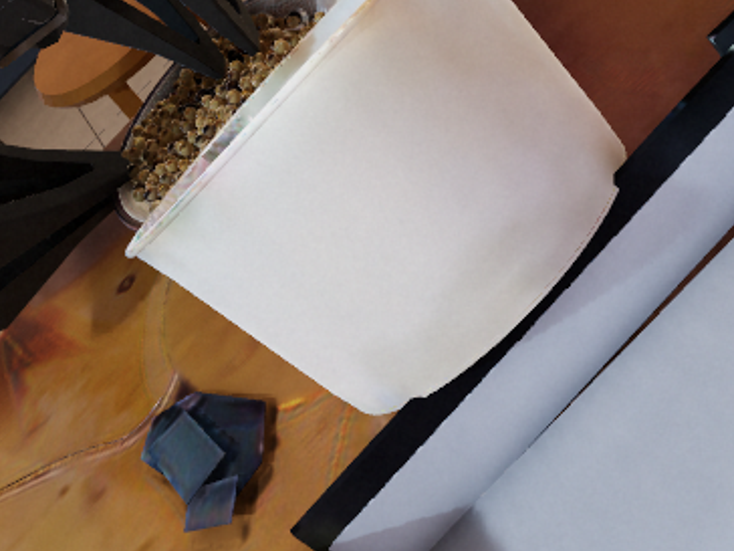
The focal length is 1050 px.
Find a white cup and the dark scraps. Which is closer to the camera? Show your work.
White cup: pixel (408, 200), depth ≈ 22.8 cm
Dark scraps: pixel (188, 441), depth ≈ 34.2 cm
Depths: 22.8 < 34.2
Answer: white cup
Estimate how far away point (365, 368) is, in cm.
24.8
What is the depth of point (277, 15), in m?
0.42
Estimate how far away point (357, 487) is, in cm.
25.0
